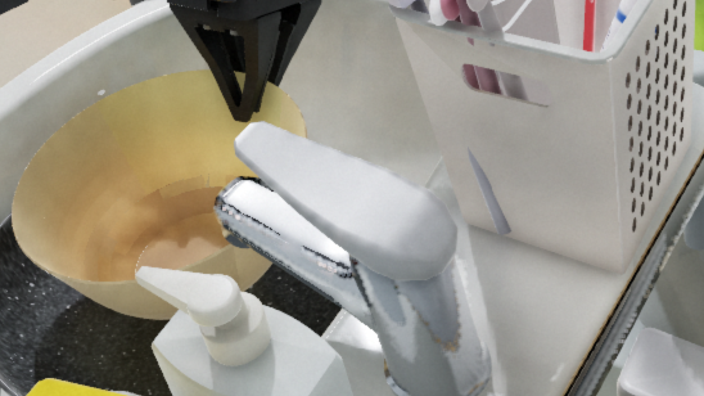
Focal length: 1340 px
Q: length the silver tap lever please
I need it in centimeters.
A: 10.8 cm
